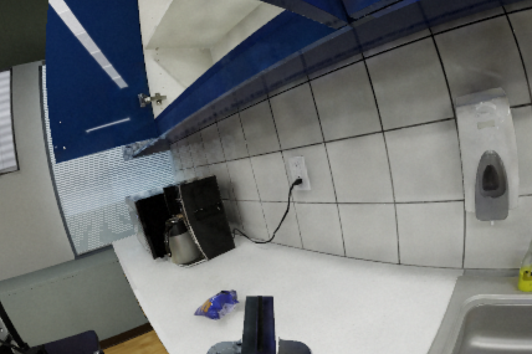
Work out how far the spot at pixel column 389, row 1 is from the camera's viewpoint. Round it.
22 cm
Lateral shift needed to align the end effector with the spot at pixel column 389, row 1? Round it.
15 cm right
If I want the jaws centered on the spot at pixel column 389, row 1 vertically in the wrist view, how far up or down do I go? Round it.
24 cm up
